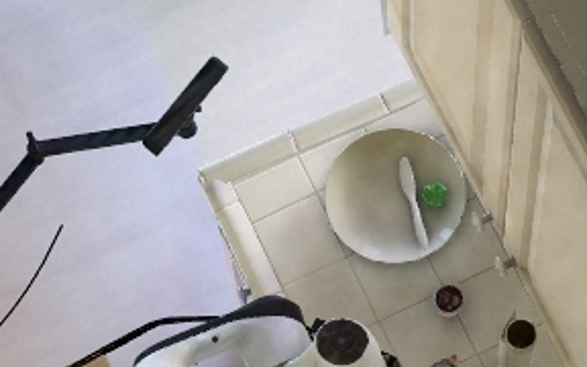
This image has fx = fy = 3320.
d(the paper towel roll located at x=524, y=335, the cabinet door located at x=563, y=233): 3 ft
the paper towel roll located at x=524, y=335 camera distance: 16 ft
camera range to pixel x=27, y=219: 20 ft
